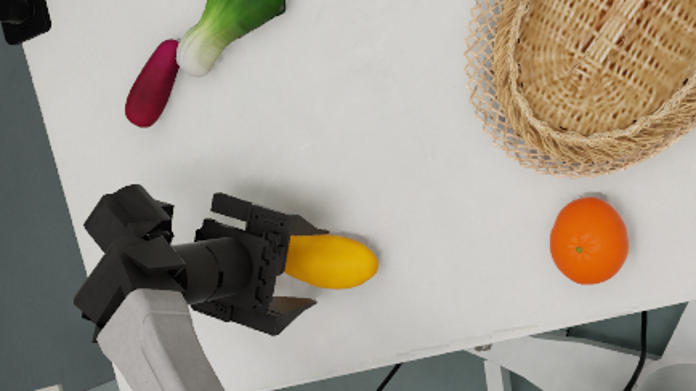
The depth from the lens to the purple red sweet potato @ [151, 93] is 112.5 cm.
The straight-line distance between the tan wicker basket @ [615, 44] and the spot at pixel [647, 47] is 2.9 cm.
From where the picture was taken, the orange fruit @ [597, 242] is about 87.9 cm away.
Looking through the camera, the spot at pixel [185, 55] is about 109.4 cm away.
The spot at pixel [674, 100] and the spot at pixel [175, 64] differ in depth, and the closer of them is the spot at pixel [674, 100].
